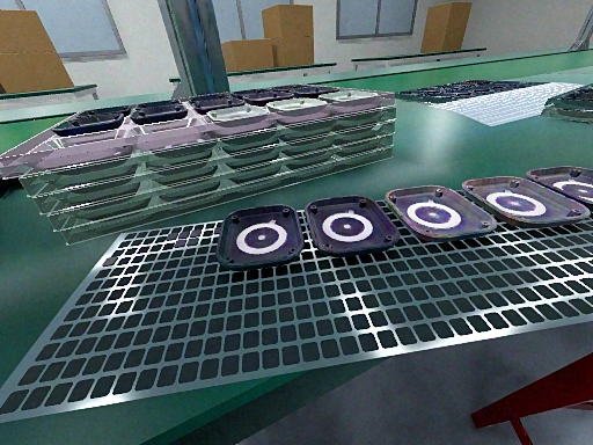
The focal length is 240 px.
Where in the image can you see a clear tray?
(145,216)

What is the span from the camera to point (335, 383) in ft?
0.27

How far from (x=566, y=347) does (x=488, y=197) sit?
104.3 cm

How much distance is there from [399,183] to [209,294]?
13.2cm

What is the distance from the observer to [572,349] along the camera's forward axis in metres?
0.74

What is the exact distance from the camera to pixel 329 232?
0.11 metres

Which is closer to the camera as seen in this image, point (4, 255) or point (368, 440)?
point (4, 255)

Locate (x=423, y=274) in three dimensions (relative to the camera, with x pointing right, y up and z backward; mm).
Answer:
(48, -20, -92)

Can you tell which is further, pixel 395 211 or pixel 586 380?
pixel 586 380

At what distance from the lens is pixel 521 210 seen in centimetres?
11.6

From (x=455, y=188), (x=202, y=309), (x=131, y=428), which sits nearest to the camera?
(x=131, y=428)

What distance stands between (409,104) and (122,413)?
45.0 centimetres

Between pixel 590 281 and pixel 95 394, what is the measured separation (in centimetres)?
16.0

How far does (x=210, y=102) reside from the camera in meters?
0.20

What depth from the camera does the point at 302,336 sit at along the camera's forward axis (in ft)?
0.25

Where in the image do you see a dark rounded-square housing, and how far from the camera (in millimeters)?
(263, 228), 119 millimeters

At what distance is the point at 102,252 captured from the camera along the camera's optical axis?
0.396ft

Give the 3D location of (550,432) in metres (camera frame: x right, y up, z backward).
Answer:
(0.620, -0.513, -0.589)

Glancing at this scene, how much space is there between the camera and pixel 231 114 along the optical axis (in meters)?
0.17
